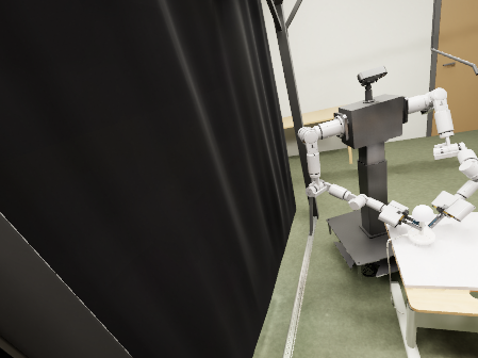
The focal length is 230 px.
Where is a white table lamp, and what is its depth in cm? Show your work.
Location: (421, 212)
Edge pixels: (417, 243), (429, 207)
Size in pixels = sqrt((429 - 417)^2 + (243 - 207)^2) = 38 px
Actual size: about 19.6 cm
Depth = focal length * actual size / size in pixels = 230 * 19.6 / 38 = 118.6 cm
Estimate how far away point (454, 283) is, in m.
0.974
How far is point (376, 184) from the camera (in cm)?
154.8
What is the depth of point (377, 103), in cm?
130.1
